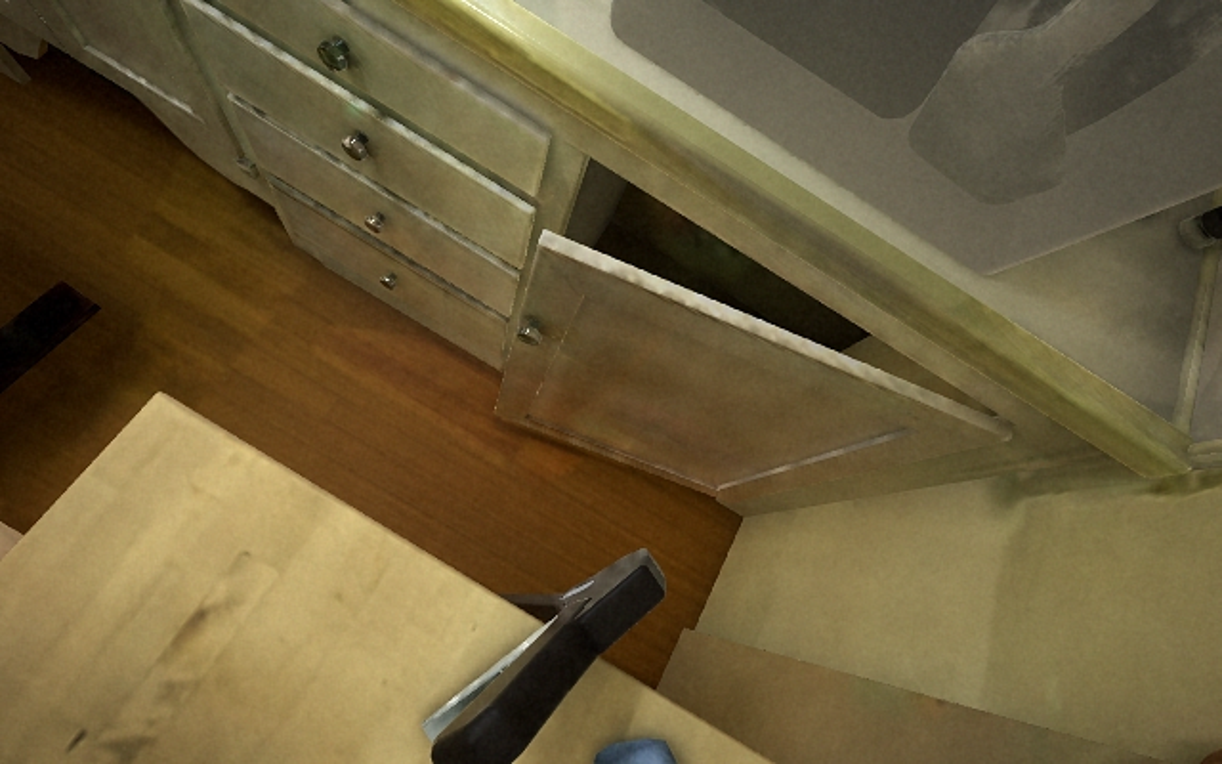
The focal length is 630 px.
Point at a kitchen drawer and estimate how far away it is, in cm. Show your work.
Location: (312, 111)
Endpoints: (194, 32), (528, 239)
Size in the image = sqrt((528 - 194)**2 + (239 - 32)**2) = 393 px
Physical size ~ 45.2 cm
Distance = focal length * physical size / size in the image = 630 * 45.2 / 393 = 72.5 cm
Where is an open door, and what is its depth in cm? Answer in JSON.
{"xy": [816, 405], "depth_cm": 71.5}
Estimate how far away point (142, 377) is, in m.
1.160
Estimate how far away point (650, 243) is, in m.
1.379
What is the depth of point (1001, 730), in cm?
52.1
